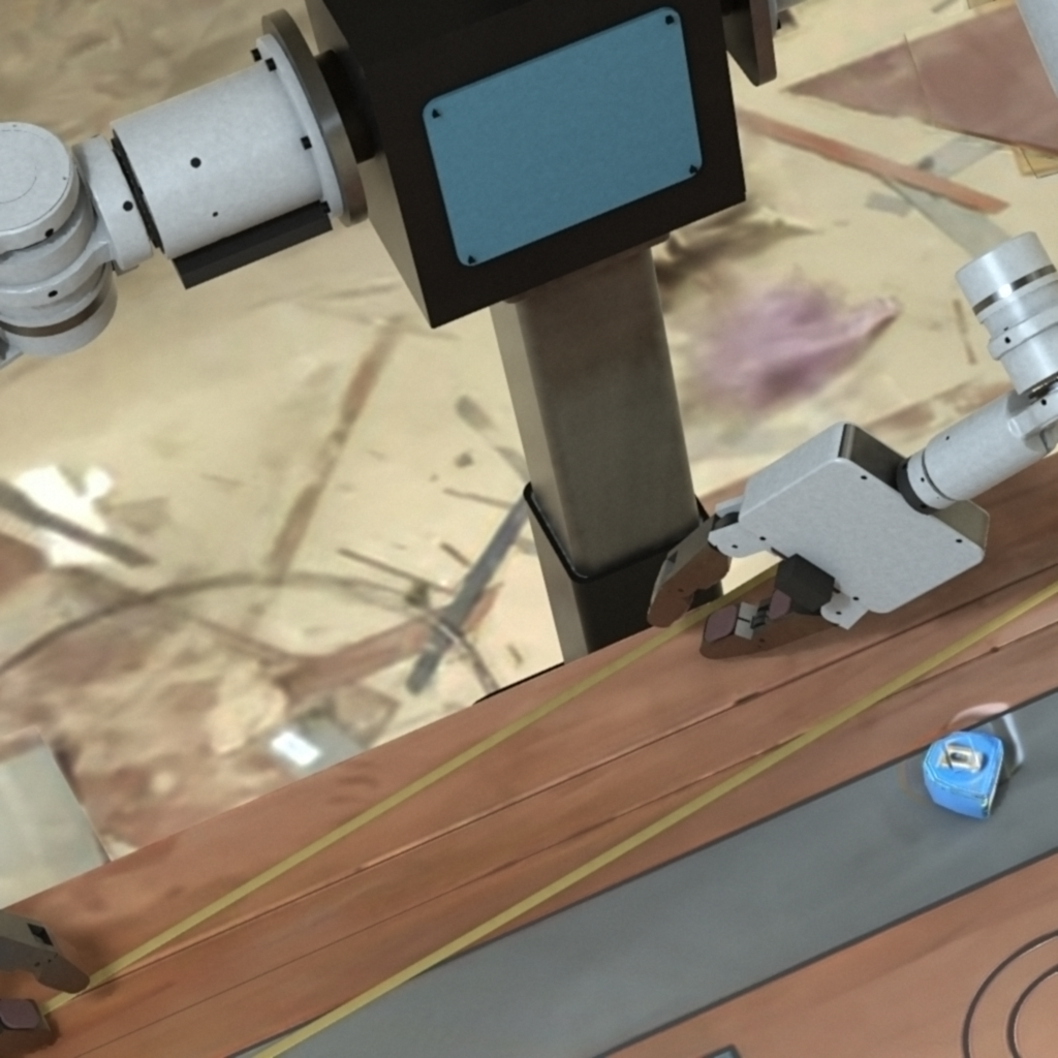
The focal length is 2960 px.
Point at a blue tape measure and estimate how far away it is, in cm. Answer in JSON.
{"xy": [964, 772], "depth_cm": 230.6}
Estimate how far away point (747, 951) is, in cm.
227.1
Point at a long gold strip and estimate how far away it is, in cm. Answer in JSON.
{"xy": [486, 746], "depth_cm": 243.4}
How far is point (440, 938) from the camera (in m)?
2.323
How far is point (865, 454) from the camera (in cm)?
220.3
